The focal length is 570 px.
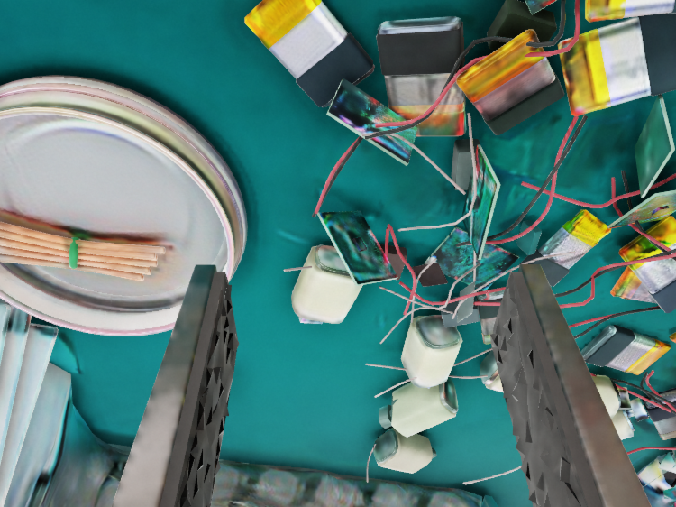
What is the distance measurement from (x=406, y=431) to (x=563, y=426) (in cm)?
15.6

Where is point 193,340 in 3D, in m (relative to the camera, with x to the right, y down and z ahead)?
(-0.025, 0.015, 0.100)

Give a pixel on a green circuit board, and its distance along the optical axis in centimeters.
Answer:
[653,162], 15.4 centimeters

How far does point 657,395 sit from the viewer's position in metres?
0.24

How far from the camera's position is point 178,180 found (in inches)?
6.90

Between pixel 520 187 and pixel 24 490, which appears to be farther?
pixel 24 490

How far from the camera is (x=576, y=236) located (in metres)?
0.19

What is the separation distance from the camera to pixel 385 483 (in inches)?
11.94

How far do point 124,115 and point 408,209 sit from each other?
89 millimetres

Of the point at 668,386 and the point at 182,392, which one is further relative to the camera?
the point at 668,386

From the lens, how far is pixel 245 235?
0.18 m

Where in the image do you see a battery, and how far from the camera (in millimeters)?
(332, 57), 148 millimeters

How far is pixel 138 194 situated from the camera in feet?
0.59

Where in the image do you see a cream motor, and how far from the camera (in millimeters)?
(406, 409), 236 millimeters

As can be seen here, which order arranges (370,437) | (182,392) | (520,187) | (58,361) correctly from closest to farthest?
1. (182,392)
2. (520,187)
3. (58,361)
4. (370,437)

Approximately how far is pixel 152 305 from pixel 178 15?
107 mm

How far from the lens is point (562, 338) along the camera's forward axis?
0.327 feet

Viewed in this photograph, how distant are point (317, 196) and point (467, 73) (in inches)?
2.52

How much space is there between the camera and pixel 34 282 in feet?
0.67

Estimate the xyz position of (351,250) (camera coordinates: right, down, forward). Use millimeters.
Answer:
(4, -1, 171)
